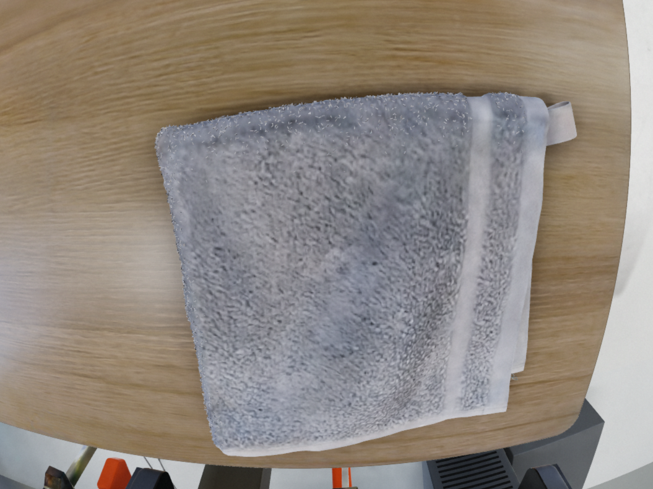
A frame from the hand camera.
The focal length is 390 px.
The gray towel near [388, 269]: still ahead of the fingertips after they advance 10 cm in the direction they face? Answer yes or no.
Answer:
No.
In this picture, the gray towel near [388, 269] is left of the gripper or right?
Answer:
Looks like right.
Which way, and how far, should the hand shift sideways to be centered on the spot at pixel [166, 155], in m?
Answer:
That's 0.072 m left.
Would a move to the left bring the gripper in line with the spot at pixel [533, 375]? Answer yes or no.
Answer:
No.
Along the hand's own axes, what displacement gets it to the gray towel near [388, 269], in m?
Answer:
Move 0.019 m right, 0.029 m up and 0.079 m forward.
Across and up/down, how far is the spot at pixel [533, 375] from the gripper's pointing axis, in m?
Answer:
In the gripper's frame, pointing the fingers straight at the spot at pixel [533, 375] calls for a shift of 0.122 m right and 0.056 m down.
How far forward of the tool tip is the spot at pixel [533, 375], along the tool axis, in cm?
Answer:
The spot at pixel [533, 375]: 10.9 cm.
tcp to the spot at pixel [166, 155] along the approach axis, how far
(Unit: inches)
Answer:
Roughly 3.0 in ahead of the tips.
